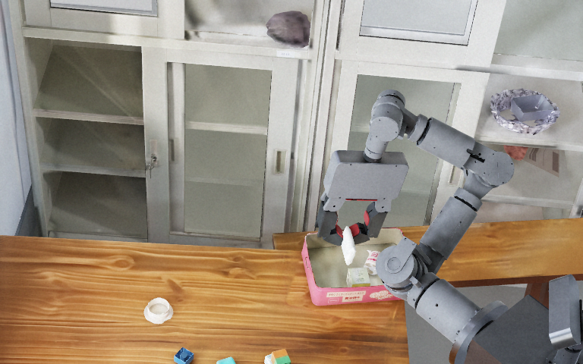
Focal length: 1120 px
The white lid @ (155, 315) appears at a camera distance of 2.6 metres.
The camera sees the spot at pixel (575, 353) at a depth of 2.1 metres.
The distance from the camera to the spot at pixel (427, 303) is 2.3 metres.
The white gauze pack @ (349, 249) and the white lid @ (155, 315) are 0.5 metres apart.
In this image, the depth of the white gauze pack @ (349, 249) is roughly 2.7 metres.
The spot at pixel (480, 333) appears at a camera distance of 2.2 metres.
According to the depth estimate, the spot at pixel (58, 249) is 2.7 metres from the camera.
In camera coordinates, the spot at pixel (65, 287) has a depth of 2.6 metres.
